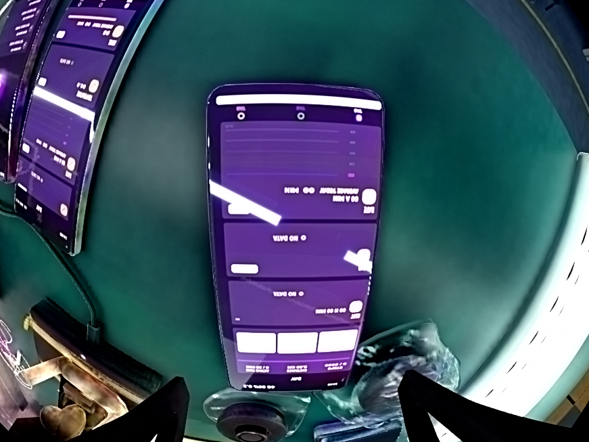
The straight-line distance between the gripper tips and the phone seen at <293, 208> is 0.075 meters.
To line the gripper up with the point at <210, 191>, it should move 0.035 meters left and 0.072 meters up.
The approach-axis offset between the TCP and the white tray seen at <545, 300> is 0.028 meters.
The hand-frame displacement from the fingertips to the point at <271, 332> is 0.011 meters left, 0.003 meters up and 0.037 meters forward.
With the gripper as reference, the white tray seen at <545, 300> sits to the right.
The approach depth from the fingertips to the dark cable seen at <93, 327> is about 0.041 meters.
In camera coordinates, the point at <210, 191> has a depth of 0.100 meters.
